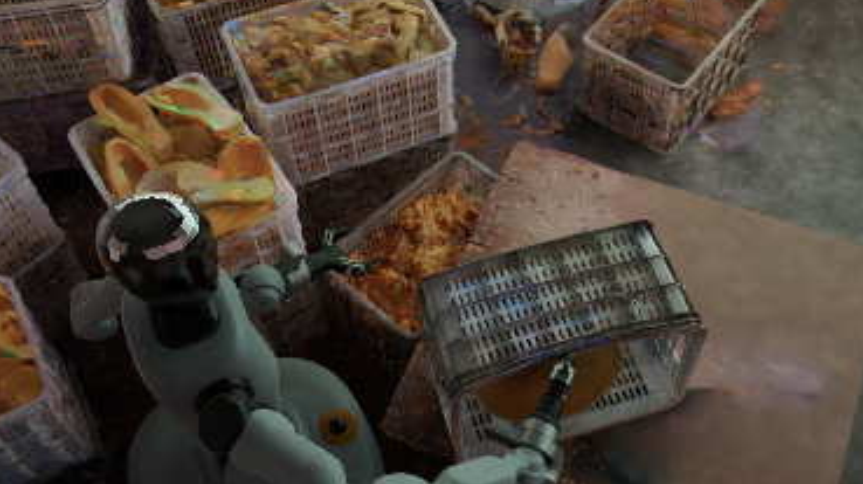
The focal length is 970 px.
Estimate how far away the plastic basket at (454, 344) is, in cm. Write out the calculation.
Physical span ≈ 53.3 cm
Opposite edges: (433, 374), (689, 300)
Span in the image = √((689 − 433)² + (374 − 300)²) = 266 px
Distance from the camera = focal length × physical span ÷ span in the image = 970 × 53.3 ÷ 266 = 194.4 cm
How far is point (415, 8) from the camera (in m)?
2.440
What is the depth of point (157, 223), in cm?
142.3
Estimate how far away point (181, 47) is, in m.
2.628
